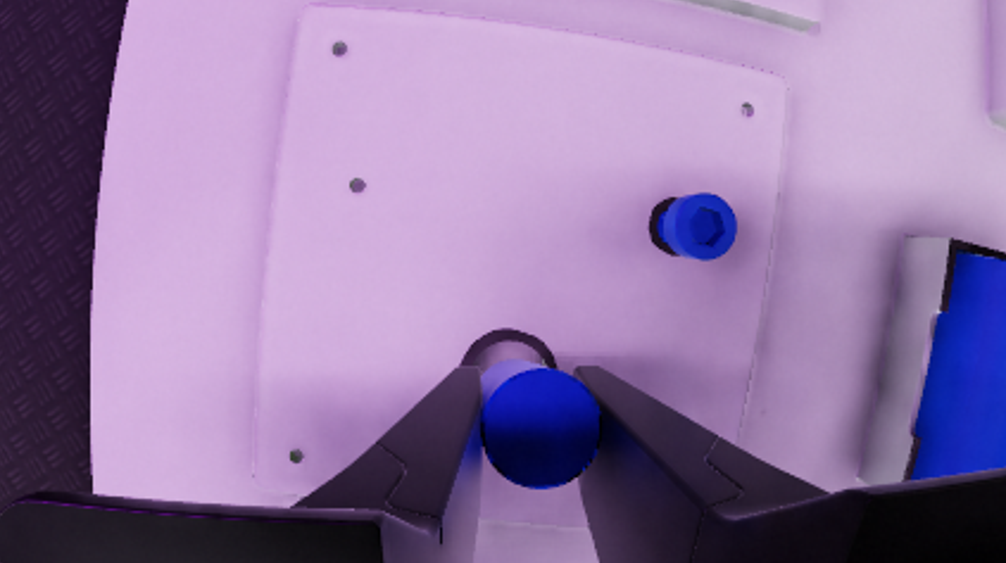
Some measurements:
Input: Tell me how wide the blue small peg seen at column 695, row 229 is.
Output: about 0.5in
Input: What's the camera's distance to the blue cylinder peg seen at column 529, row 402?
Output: about 3.4in
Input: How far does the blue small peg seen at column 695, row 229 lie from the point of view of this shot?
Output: about 5.0in
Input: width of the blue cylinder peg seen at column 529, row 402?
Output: about 0.6in
